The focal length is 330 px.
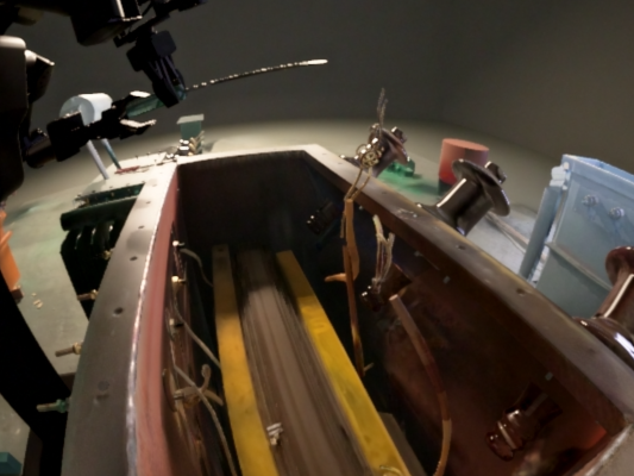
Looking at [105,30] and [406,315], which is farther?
[105,30]

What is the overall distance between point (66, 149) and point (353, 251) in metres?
0.814

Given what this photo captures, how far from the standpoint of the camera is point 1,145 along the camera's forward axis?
0.452m

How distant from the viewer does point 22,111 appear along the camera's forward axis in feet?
1.650

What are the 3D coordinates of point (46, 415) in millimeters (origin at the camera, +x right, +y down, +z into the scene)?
(-881, 520, 688)

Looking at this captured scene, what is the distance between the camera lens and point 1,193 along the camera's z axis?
46.3 centimetres

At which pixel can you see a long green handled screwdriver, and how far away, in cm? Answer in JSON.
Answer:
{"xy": [180, 93], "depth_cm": 52.0}

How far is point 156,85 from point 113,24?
158mm

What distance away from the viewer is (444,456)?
0.988ft

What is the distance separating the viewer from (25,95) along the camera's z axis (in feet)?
1.661

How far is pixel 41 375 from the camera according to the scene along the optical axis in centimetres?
69.3

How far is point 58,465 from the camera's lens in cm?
66.5

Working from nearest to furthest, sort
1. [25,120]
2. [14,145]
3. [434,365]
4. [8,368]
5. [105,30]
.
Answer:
[434,365], [105,30], [14,145], [8,368], [25,120]

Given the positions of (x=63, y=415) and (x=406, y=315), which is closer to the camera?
(x=406, y=315)

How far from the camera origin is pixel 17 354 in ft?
1.984

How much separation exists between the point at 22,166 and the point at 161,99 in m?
0.422

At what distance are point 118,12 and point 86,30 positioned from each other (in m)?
0.052

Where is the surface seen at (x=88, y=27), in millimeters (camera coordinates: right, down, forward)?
(-321, -299, 319)
